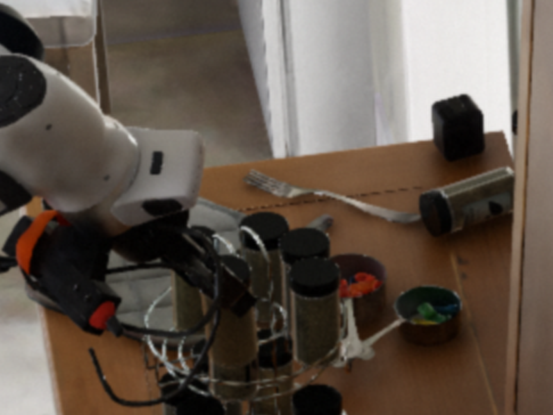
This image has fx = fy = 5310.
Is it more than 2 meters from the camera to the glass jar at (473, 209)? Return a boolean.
True

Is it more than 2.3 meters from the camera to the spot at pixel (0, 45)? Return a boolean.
True

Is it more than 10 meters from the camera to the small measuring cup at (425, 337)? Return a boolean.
False

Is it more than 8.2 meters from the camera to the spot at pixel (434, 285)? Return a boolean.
False

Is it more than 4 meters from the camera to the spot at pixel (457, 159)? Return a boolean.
True

